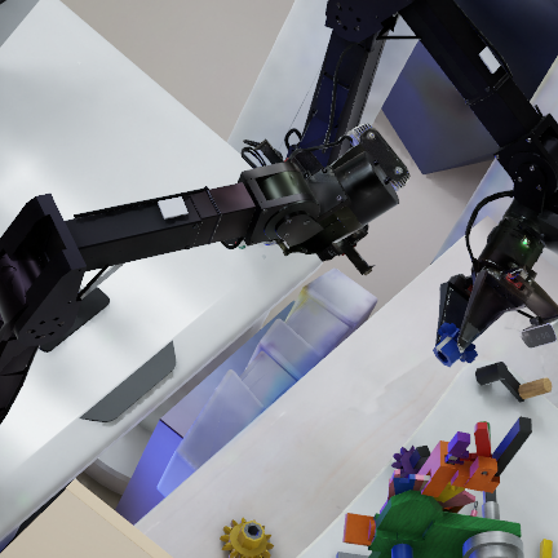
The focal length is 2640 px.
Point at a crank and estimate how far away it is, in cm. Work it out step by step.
Location: (490, 371)
Endpoints: (476, 370), (544, 393)
Span in the image = sqrt((544 - 476)^2 + (393 - 370)^2) = 72 px
Physical span ≈ 8.1 cm
Depth = focal length * physical span / span in the image = 2640 * 8.1 / 72 = 297.0 cm
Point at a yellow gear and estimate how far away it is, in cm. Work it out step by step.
Location: (246, 536)
Endpoints: (219, 537), (269, 537)
Span in the image = 269 - 219 = 50 px
Physical span ≈ 5.5 cm
Depth = focal length * physical span / span in the image = 2640 * 5.5 / 50 = 290.4 cm
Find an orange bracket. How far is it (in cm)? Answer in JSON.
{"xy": [496, 466], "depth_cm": 258.0}
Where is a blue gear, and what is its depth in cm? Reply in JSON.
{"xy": [447, 355], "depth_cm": 275.1}
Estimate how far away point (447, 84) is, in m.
4.114
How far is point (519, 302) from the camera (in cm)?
275.4
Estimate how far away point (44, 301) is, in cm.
235.8
